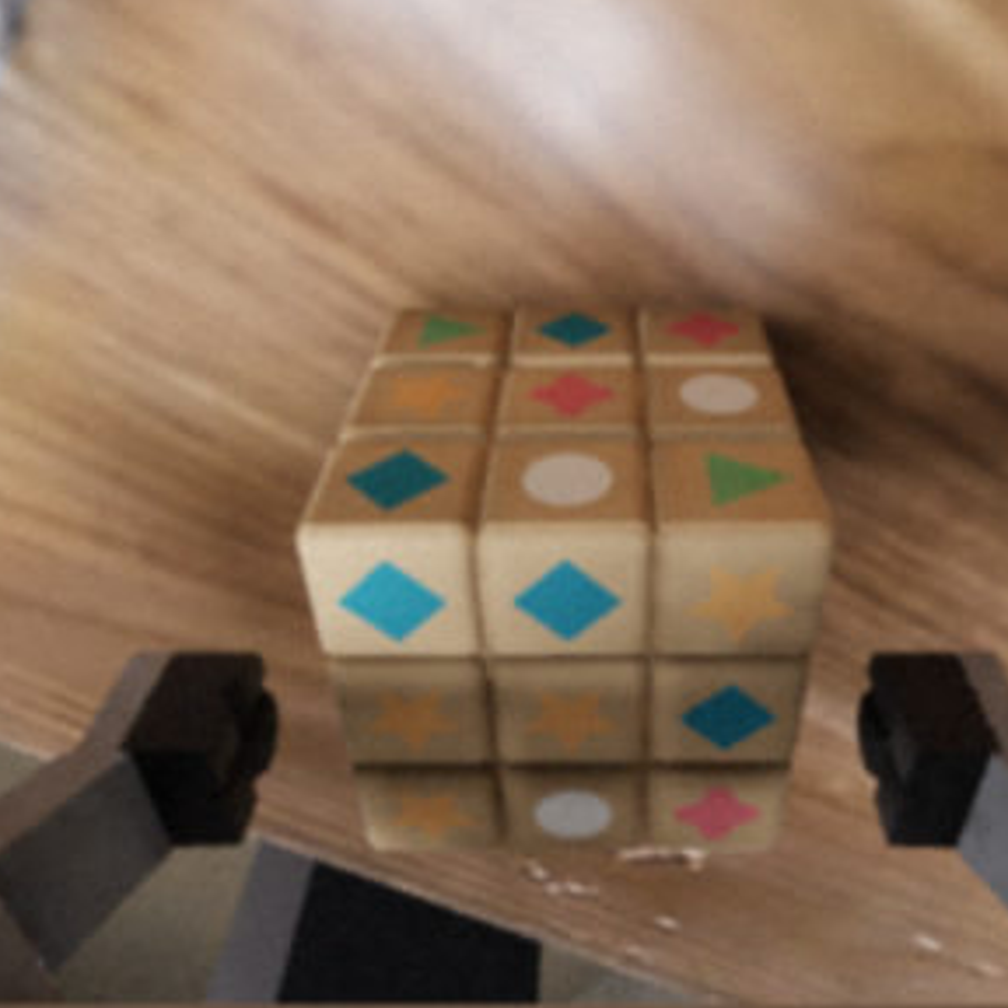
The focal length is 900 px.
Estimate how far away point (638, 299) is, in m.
0.138
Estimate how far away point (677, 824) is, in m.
0.119
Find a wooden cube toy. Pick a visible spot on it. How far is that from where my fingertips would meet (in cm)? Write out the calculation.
Where the fingertips would meet: at (567, 678), depth ≈ 11.9 cm
Wooden cube toy: at (530, 659), depth ≈ 10.3 cm
Ahead = object depth - fingertip depth = 10.3 - 11.9 = -1.6 cm
Right of the fingertips ≈ -0.4 cm
Down from the fingertips ≈ -0.6 cm
Total distance = √(ahead² + right² + down²) = √((-1.6)² + (-0.4)² + (-0.6)²) = 1.8 cm
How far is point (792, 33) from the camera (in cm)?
11.7
